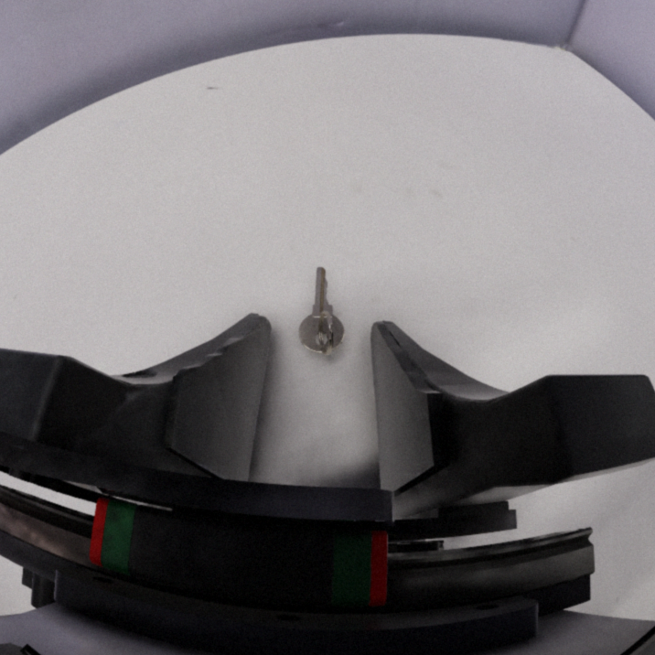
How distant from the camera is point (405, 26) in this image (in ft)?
1.16

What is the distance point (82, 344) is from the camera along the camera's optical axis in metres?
0.15

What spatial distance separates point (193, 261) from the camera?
0.572 ft

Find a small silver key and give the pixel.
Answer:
(334, 333)

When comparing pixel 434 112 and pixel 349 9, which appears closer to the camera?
pixel 434 112

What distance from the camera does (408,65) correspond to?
10.90 inches

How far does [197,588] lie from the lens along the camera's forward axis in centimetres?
2.5

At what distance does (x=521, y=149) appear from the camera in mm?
224

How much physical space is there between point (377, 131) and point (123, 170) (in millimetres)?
180

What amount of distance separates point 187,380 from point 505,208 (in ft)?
0.67

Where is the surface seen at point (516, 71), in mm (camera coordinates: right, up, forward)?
(214, 289, 296)

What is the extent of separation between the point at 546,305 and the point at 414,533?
0.487 ft

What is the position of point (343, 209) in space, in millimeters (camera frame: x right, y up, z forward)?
(9, 64, 189)

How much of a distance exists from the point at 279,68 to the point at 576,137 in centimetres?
28.0

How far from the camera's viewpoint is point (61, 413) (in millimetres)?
35

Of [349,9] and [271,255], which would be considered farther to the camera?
[349,9]

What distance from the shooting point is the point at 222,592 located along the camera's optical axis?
2.5 centimetres

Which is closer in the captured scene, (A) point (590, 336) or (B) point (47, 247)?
(A) point (590, 336)
